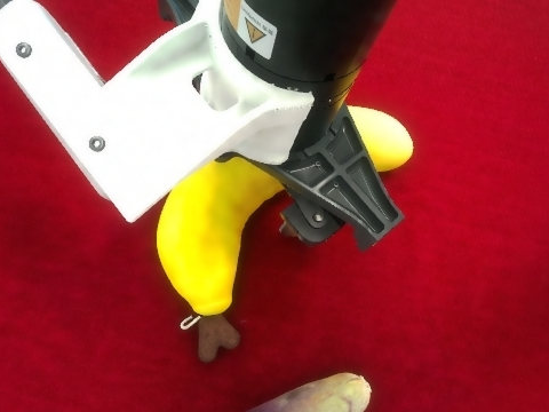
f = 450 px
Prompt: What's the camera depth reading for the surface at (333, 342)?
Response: 284 mm

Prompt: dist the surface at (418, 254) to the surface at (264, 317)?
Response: 110 mm

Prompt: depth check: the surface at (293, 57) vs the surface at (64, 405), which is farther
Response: the surface at (64, 405)

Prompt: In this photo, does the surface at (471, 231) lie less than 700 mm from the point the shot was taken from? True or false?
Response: true

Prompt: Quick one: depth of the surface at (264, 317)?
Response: 287 mm

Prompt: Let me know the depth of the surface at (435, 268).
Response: 295 mm

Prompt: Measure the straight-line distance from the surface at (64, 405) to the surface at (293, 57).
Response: 248 mm

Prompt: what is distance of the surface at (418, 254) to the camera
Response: 297 mm

